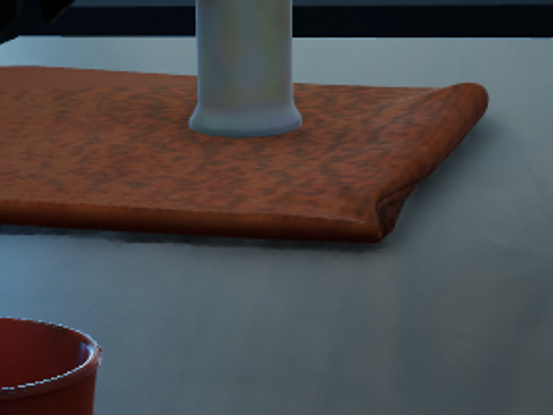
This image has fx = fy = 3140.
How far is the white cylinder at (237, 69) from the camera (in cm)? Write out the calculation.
True size ~ 2.4 cm
Opposite edges: (197, 69), (291, 69)
Size in the image = 291 - 197 = 94 px
Distance = focal length * true size / size in the image = 3140 * 2.4 / 94 = 80.2 cm
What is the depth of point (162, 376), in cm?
63.4
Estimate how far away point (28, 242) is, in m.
0.74
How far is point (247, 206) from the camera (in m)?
0.73
